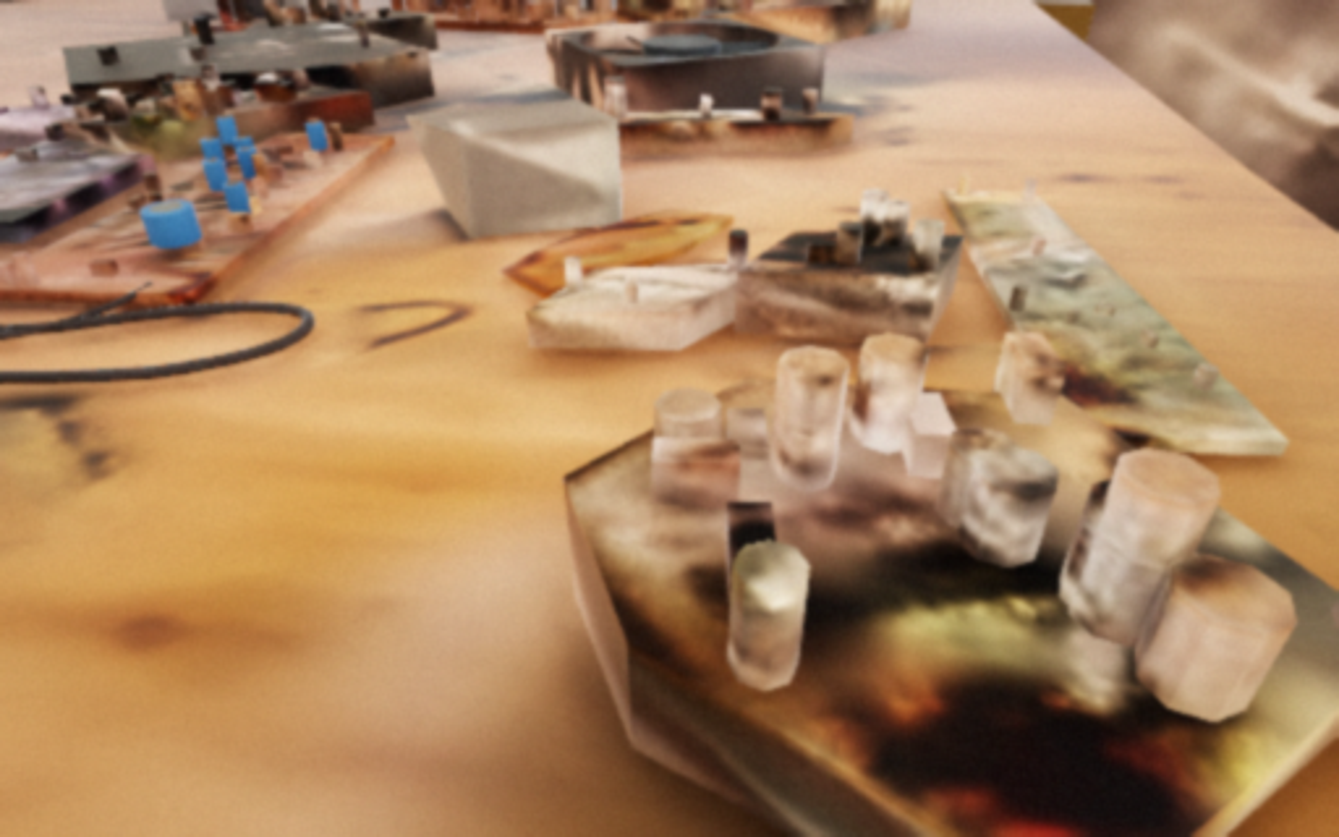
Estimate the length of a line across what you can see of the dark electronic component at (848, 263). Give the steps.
Physical span ≈ 5.1 cm
Endpoints: (756, 257), (956, 270)
Span in pixels = √((956 − 756)² + (270 − 257)²) = 200 px
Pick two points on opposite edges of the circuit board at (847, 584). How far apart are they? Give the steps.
Physical span ≈ 10.4 cm
Endpoints: (572, 584), (1327, 584)
Span in pixels = 1327 − 572 = 755 px
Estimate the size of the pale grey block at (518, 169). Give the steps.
Physical span ≈ 6.1 cm
Endpoints: (431, 177), (619, 160)
Span in pixels = √((619 − 431)² + (177 − 160)²) = 189 px
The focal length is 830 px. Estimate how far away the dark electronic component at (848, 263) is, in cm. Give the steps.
Depth = focal length × physical span ÷ span in pixels = 830 × 5.1 ÷ 200 = 21.2 cm
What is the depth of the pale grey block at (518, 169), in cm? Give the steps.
Depth = focal length × physical span ÷ span in pixels = 830 × 6.1 ÷ 189 = 26.8 cm
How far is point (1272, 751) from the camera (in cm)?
9.4
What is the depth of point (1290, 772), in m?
0.104
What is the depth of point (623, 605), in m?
0.103
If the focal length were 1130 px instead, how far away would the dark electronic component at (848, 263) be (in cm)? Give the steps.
Depth = focal length × physical span ÷ span in pixels = 1130 × 5.1 ÷ 200 = 28.8 cm
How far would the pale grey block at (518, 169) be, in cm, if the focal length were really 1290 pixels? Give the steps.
Depth = focal length × physical span ÷ span in pixels = 1290 × 6.1 ÷ 189 = 41.6 cm
